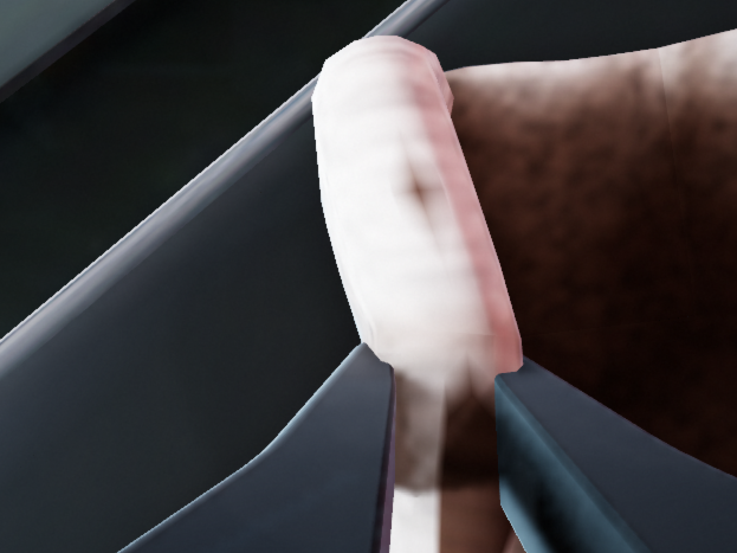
range the spot at column 547, row 231 to the spot at column 677, row 156 (metres):
0.016
closer to viewer the spot at column 251, row 486 vs the spot at column 587, row 346:
spot at column 251, row 486
camera range to the spot at column 419, row 238 (metres):
0.069
direct distance the spot at column 419, row 238–the spot at column 566, row 396 (metres):
0.017
camera depth of the spot at column 677, row 156 (metres):
0.092
the spot at column 566, row 396 depth from viewpoint (metres):
0.061
depth at the spot at column 547, row 231 (metres):
0.094
